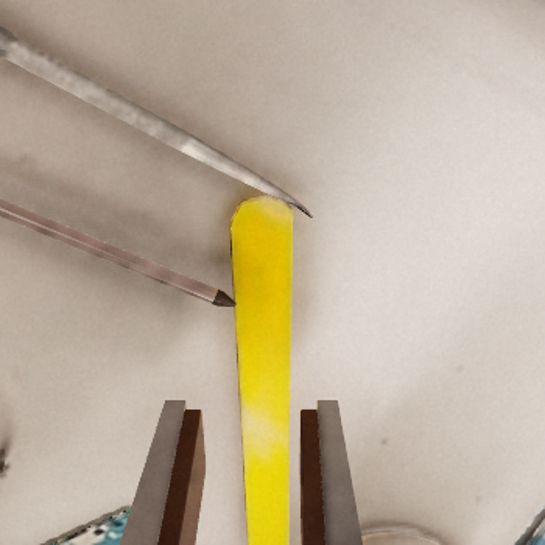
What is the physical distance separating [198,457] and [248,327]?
2.8 cm

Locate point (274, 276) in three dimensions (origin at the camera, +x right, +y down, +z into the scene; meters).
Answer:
(0.001, 0.000, 0.123)

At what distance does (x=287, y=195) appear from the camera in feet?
0.370

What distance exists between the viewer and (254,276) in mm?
123

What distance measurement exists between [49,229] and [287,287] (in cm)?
4.6

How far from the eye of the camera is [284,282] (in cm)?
12.4

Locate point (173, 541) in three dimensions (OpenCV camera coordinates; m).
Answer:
(-0.014, 0.037, 0.093)

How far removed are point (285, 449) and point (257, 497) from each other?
16 mm

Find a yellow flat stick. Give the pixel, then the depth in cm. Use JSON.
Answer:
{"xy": [270, 460], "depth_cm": 14.9}

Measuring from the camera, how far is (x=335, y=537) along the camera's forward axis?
0.304ft

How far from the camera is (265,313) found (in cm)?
12.8

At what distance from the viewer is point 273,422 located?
143 millimetres

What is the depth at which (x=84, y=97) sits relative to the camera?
0.338 feet

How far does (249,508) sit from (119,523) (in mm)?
34

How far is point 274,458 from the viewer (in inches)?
5.85
